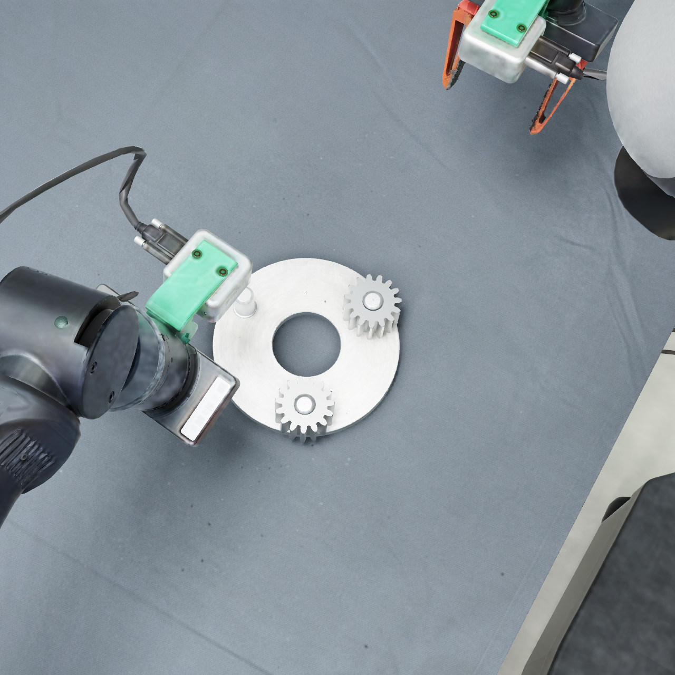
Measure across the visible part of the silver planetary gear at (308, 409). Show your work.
Physical span ≈ 4.3 cm
Endpoints: (274, 409), (334, 409)
Apparent span = 334 − 274 = 60 px
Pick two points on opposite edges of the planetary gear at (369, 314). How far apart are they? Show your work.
Physical span ≈ 4.4 cm
Endpoints: (366, 336), (376, 277)
Apparent span = √((376 − 366)² + (336 − 277)²) = 60 px
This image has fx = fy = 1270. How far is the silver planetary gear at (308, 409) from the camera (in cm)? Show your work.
Depth = focal length × physical span / apparent span = 1270 × 4.3 / 60 = 91.0 cm
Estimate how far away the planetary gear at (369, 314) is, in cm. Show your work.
Depth = focal length × physical span / apparent span = 1270 × 4.4 / 60 = 93.1 cm
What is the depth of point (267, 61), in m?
1.018
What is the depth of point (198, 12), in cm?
103.1
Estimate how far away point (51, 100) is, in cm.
99.8
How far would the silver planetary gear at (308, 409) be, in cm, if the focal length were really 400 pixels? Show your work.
Depth = focal length × physical span / apparent span = 400 × 4.3 / 60 = 28.7 cm
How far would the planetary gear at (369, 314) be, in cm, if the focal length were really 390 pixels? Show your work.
Depth = focal length × physical span / apparent span = 390 × 4.4 / 60 = 28.6 cm
